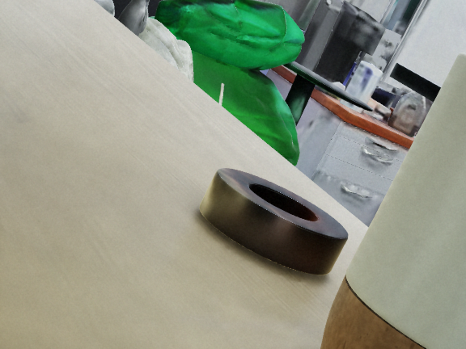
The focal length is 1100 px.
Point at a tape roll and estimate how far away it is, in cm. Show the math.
Pixel: (235, 213)
Edge pixels: (207, 189), (339, 255)
Apparent size = √((339 − 207)² + (255 − 189)²) = 148 px
Real size ≈ 6.4 cm
Depth = focal length × real size ÷ apparent size = 1100 × 6.4 ÷ 148 = 47.6 cm
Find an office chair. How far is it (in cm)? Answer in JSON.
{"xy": [324, 86], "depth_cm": 238.2}
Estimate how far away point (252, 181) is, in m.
0.501
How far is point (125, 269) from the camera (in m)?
0.365
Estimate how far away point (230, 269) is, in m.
0.424
